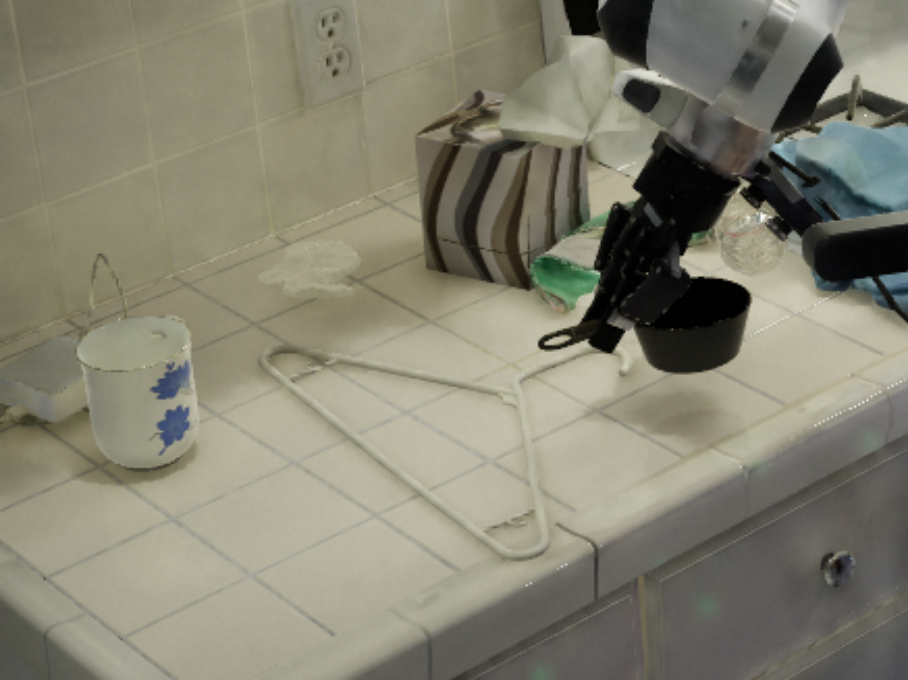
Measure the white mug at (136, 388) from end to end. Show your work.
Physical size ≈ 12.4 cm
Opposite edges: (130, 318), (145, 471)
Size in the image = √((145 − 130)² + (471 − 318)²) = 154 px
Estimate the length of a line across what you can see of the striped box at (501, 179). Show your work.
Physical size ≈ 18.3 cm
Opposite edges: (495, 91), (510, 286)
Size in the image = √((510 − 495)² + (286 − 91)²) = 196 px
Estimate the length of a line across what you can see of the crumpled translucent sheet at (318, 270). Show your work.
Physical size ≈ 7.8 cm
Opposite edges: (270, 270), (355, 270)
Size in the image = 355 − 270 = 85 px
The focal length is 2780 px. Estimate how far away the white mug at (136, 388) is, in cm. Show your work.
Depth = focal length × physical size / size in the image = 2780 × 12.4 / 154 = 223.8 cm
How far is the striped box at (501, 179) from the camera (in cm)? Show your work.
Depth = focal length × physical size / size in the image = 2780 × 18.3 / 196 = 259.6 cm
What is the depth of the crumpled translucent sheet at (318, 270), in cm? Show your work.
Depth = focal length × physical size / size in the image = 2780 × 7.8 / 85 = 255.1 cm
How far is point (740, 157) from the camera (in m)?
2.133
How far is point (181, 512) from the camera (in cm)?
213.9
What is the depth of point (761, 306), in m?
2.385
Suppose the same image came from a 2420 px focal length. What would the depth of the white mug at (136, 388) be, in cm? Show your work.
Depth = focal length × physical size / size in the image = 2420 × 12.4 / 154 = 194.9 cm
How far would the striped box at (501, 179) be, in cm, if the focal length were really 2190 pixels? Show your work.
Depth = focal length × physical size / size in the image = 2190 × 18.3 / 196 = 204.5 cm
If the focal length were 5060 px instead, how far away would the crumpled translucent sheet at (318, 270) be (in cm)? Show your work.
Depth = focal length × physical size / size in the image = 5060 × 7.8 / 85 = 464.3 cm
